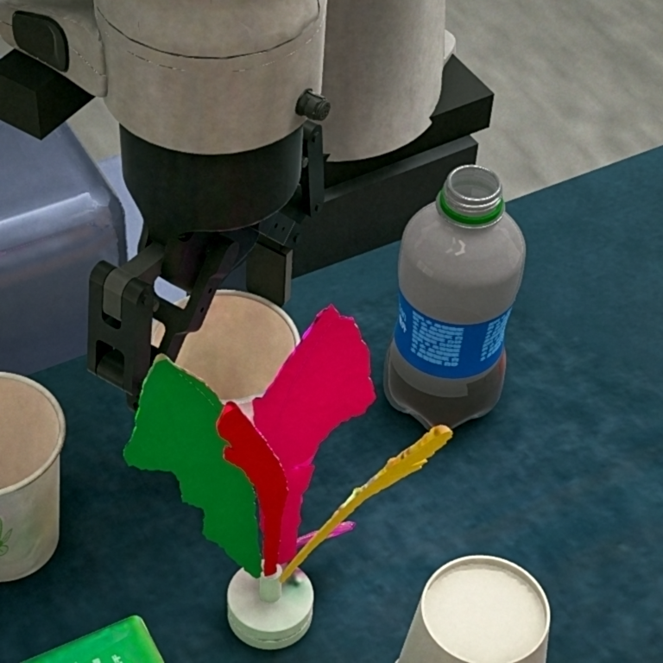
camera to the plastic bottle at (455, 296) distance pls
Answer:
The depth is 72.4 cm.
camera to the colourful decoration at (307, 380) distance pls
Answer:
The depth is 65.7 cm.
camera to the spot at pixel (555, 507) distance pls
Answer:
The depth is 77.9 cm.
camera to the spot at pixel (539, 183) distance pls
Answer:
The depth is 206.1 cm.
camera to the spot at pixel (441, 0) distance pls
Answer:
The depth is 93.7 cm.
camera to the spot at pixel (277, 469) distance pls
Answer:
The depth is 62.2 cm.
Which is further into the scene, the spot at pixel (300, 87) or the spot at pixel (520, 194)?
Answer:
That's the spot at pixel (520, 194).
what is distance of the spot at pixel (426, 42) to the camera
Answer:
Roughly 91.8 cm from the viewpoint.
